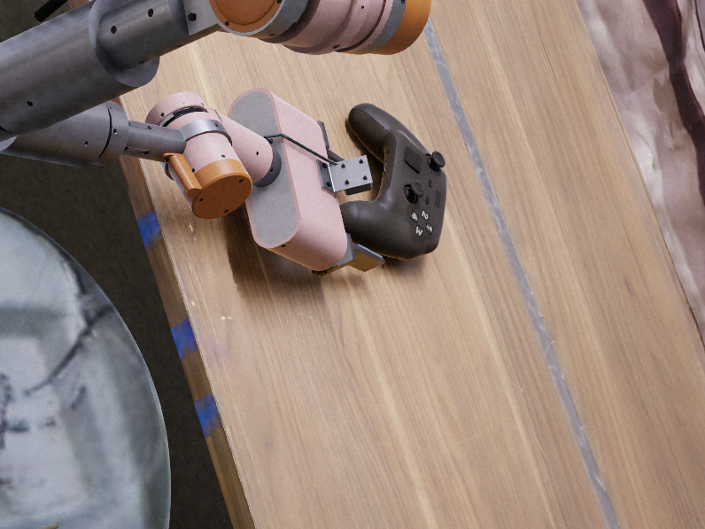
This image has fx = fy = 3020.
Not the pixel distance, the real one: how far is the black game controller at x=399, y=212 from the point at x=545, y=26?
It's about 1.6 ft.
Which one is closer to the lens, the black game controller at x=399, y=212 or the point at x=545, y=26, in this image?
The black game controller at x=399, y=212.
Could you work out the distance between the point at x=563, y=414 and the point at x=661, y=121?
I get 1.4 ft.
In this picture, how far from the camera is the point at x=563, y=414?
Around 9.3 ft.
Find the distance between the point at x=661, y=121 and the camera.
That's 10.2 ft.
Are the camera and the point at x=367, y=35 more than 15 ft apart? Return a boolean.
False
